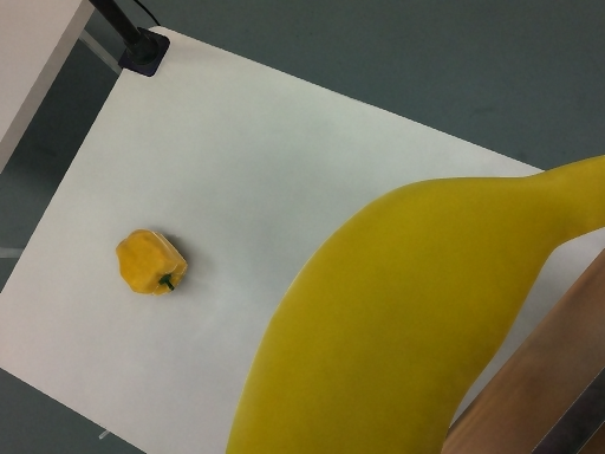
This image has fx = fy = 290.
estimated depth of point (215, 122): 18.1 inches
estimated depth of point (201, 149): 18.0 inches
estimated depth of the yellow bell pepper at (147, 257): 14.7 inches
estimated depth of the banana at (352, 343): 1.7 inches
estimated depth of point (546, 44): 47.6 inches
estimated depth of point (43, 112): 53.1 inches
